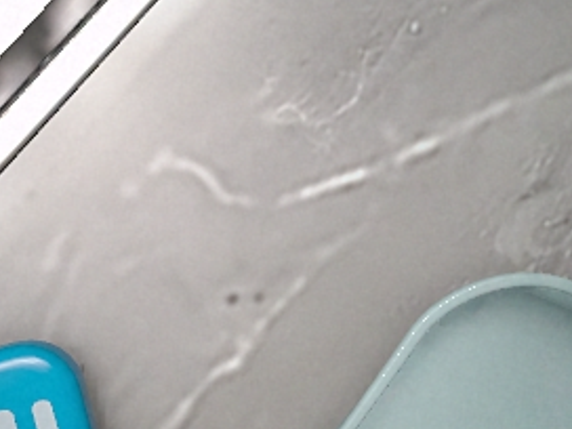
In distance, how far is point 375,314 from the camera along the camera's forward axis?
0.167 m

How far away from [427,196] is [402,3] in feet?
0.173

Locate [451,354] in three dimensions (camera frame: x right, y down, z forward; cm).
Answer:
(4.5, 3.9, 16.8)

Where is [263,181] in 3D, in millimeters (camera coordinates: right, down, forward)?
(-7, -9, 162)

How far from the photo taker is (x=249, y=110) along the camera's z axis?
162 mm

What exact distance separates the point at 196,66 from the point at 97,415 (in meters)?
0.100

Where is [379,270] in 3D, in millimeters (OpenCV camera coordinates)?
(25, 16, 167)

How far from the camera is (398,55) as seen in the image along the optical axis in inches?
6.64

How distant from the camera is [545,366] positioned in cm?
17.3

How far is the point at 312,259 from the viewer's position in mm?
164

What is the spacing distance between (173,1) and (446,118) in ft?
0.266

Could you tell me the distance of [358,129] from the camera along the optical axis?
0.167m

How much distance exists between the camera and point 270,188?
0.532ft

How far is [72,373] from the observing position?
0.464 feet

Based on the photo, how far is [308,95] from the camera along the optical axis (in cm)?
16.4
